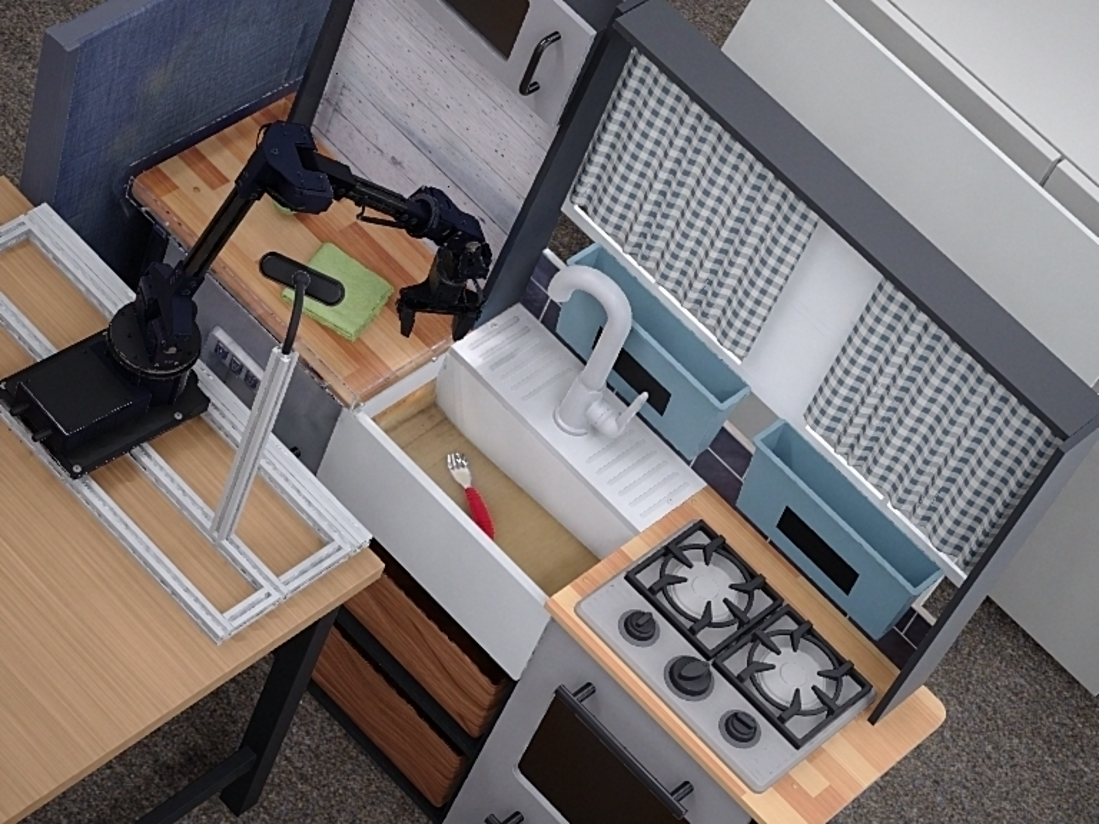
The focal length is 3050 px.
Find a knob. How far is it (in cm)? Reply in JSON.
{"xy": [697, 684], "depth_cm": 334.5}
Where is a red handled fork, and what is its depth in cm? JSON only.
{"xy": [478, 518], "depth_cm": 354.1}
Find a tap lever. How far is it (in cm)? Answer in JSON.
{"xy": [613, 418], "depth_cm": 349.5}
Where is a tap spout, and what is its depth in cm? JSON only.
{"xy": [623, 312], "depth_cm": 339.5}
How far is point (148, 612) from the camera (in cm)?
323.7
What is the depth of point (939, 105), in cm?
383.5
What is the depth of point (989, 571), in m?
3.211
